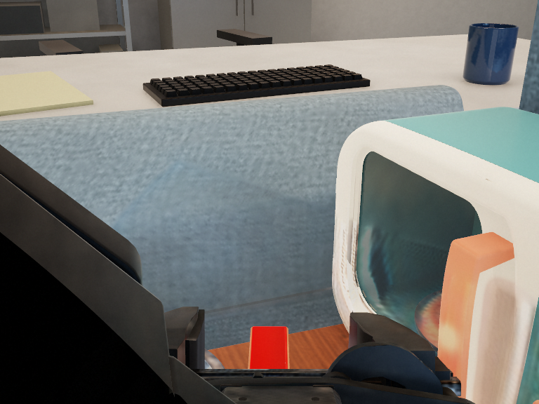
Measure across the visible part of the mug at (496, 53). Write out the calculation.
Physical span ≈ 7.8 cm
Edges: (466, 50), (513, 56)
Span in the image = √((513 − 466)² + (56 − 50)²) = 47 px
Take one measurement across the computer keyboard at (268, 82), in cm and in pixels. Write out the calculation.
Physical span ≈ 35.7 cm
Edges: (147, 93), (361, 75)
Span in the image = √((361 − 147)² + (93 − 75)²) = 215 px
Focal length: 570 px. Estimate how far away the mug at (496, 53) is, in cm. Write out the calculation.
Depth = focal length × physical span / span in the image = 570 × 7.8 / 47 = 94.6 cm
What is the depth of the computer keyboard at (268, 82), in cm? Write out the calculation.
Depth = focal length × physical span / span in the image = 570 × 35.7 / 215 = 94.6 cm
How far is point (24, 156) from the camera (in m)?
0.419
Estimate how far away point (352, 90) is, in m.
0.944
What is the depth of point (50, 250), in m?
0.018
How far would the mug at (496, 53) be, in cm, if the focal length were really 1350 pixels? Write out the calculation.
Depth = focal length × physical span / span in the image = 1350 × 7.8 / 47 = 224.0 cm
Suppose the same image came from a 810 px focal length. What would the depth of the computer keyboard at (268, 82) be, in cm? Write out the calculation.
Depth = focal length × physical span / span in the image = 810 × 35.7 / 215 = 134.5 cm
